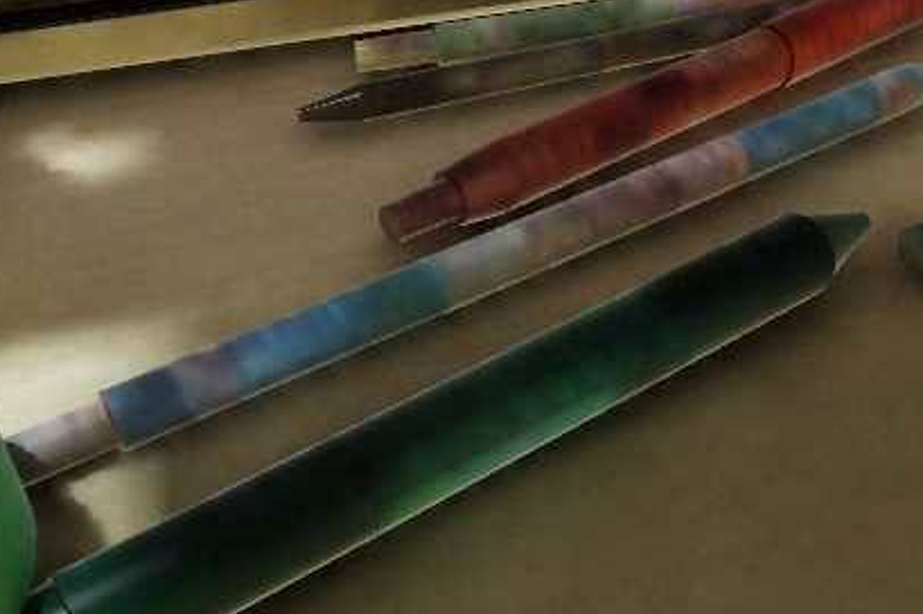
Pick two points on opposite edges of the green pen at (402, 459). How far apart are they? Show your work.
Physical size ≈ 1.2 cm
Endpoints: (377, 413), (428, 507)
Size in pixels = √((428 − 377)² + (507 − 413)²) = 107 px
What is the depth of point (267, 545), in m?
0.108
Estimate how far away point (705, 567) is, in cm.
11.1
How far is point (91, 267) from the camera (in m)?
0.181
